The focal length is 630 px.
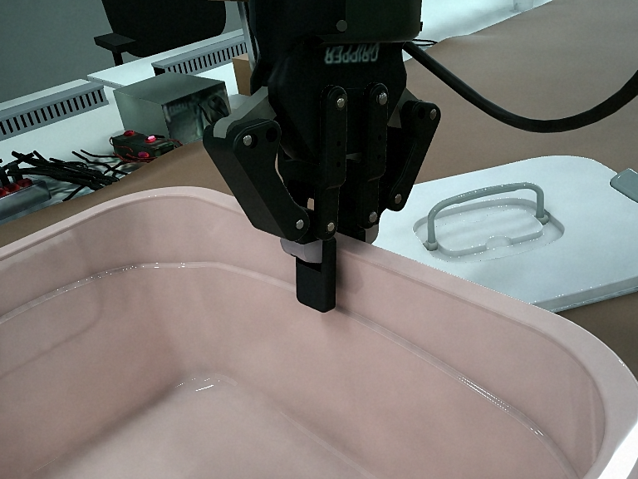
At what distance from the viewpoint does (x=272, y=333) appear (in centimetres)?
37.5

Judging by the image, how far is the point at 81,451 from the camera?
0.400m

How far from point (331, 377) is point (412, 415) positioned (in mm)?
58

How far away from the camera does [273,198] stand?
259mm

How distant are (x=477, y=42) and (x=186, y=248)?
0.959 meters

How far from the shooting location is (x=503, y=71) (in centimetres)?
102.1

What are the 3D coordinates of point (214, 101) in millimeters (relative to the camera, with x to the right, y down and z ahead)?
(-160, -212, 963)

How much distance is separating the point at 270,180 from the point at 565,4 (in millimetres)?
1351

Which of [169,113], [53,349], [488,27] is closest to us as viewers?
[53,349]

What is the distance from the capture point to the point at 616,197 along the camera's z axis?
0.589 meters

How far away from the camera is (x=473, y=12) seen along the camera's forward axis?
149.6 centimetres

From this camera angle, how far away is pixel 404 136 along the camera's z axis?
0.327 metres

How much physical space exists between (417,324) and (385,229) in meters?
0.327

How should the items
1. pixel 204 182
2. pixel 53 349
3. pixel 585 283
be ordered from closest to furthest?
pixel 53 349
pixel 585 283
pixel 204 182

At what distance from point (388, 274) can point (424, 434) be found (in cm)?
8.4

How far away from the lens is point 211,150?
0.845ft

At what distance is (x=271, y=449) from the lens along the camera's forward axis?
0.383 metres

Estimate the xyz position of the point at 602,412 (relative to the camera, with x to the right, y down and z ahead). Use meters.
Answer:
(0.088, 0.053, 0.194)

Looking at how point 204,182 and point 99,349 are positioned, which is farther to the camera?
point 204,182

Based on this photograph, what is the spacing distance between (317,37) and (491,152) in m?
0.540

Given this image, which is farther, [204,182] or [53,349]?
[204,182]

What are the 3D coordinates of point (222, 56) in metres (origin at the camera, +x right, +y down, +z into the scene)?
(-0.212, -0.399, 1.375)

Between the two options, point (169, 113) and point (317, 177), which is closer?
point (317, 177)
